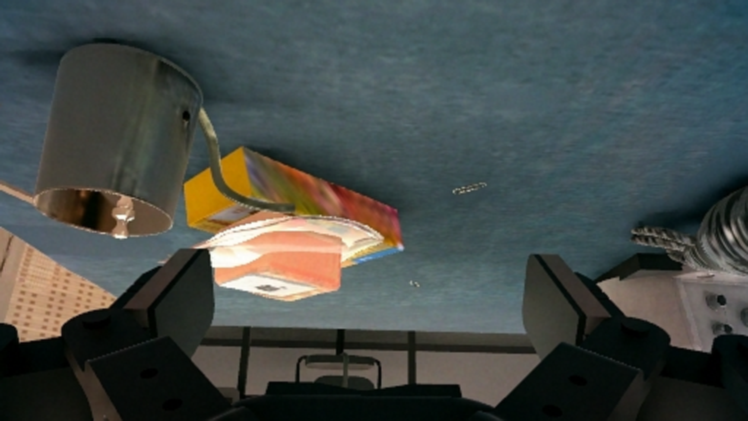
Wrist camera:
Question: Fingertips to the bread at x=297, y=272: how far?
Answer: 248 mm.

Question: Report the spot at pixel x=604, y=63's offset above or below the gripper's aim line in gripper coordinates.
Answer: Up by 52 mm.

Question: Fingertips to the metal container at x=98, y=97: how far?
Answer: 184 mm.

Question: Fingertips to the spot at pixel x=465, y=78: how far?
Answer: 174 mm.

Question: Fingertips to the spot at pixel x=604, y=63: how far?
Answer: 199 mm.

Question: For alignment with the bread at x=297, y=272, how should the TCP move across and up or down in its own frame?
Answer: Left by 55 mm and down by 97 mm.

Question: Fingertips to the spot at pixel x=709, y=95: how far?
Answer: 257 mm.

